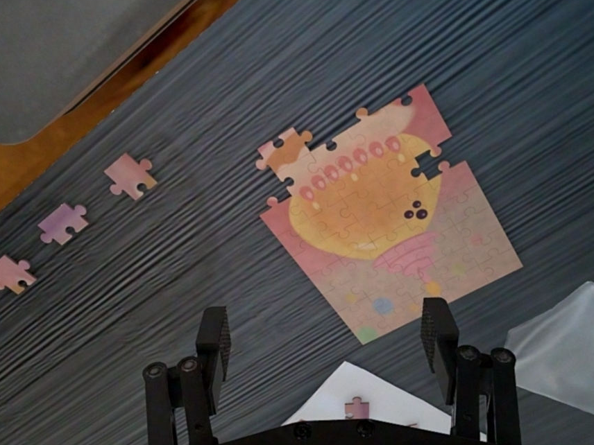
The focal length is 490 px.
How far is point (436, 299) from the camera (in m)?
0.17
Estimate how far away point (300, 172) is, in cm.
24.5
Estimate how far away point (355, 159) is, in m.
0.24
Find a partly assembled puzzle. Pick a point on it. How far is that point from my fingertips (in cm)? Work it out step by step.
Where the fingertips would meet: at (325, 324), depth ≈ 17.8 cm
Partly assembled puzzle: at (348, 221), depth ≈ 25.8 cm
Forward = object depth − fingertip depth = 25.8 − 17.8 = 8.0 cm
Right of the fingertips ≈ 1.5 cm
Down from the fingertips ≈ -3.2 cm
Distance = √(forward² + right² + down²) = √(8.0² + 1.5² + (-3.2)²) = 8.7 cm
